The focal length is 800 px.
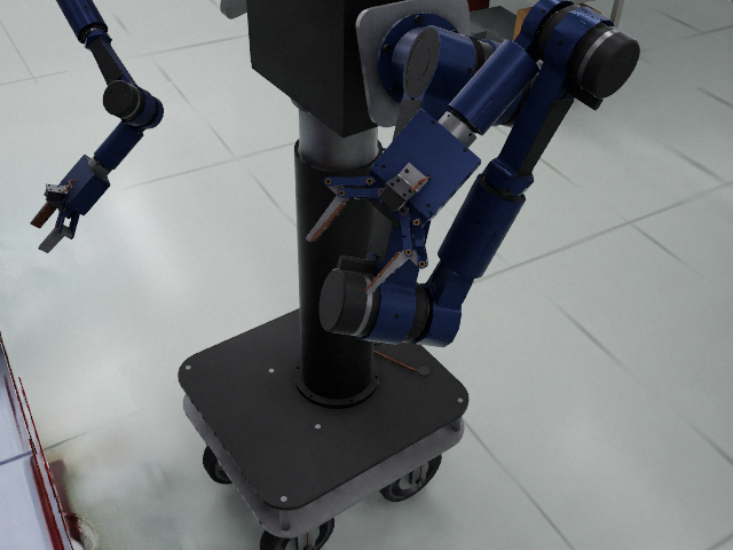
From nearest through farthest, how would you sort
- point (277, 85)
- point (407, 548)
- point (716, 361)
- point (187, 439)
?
point (277, 85), point (407, 548), point (187, 439), point (716, 361)

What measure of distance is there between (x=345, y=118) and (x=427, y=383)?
785mm

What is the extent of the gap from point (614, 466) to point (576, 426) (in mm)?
152

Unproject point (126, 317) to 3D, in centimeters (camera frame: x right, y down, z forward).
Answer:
(-74.9, 13.4, 250.1)

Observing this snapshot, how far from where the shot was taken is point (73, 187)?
150.0 centimetres

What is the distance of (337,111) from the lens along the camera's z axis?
121.4 cm

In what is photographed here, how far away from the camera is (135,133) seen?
148.2 cm

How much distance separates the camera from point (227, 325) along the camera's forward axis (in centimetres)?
248.6

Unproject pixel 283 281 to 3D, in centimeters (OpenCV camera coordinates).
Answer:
(-27.5, 2.1, 265.7)

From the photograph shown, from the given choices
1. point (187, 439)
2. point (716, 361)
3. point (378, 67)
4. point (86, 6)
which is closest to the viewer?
point (378, 67)

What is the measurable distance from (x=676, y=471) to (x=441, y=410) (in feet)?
2.557

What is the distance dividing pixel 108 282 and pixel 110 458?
726mm

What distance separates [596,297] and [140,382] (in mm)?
1464

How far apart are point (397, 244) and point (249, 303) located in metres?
1.716

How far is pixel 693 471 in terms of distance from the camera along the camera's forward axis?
6.930 ft

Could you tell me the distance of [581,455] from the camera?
214.2 cm

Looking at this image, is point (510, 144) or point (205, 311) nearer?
point (510, 144)

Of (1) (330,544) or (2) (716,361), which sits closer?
(1) (330,544)

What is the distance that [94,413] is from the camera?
2207mm

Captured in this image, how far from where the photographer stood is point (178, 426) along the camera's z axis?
2179 millimetres

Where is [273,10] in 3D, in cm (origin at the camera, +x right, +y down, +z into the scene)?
(-14.7, -41.7, 126.6)

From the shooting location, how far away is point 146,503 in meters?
1.992

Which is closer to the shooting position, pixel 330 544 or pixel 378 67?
pixel 378 67
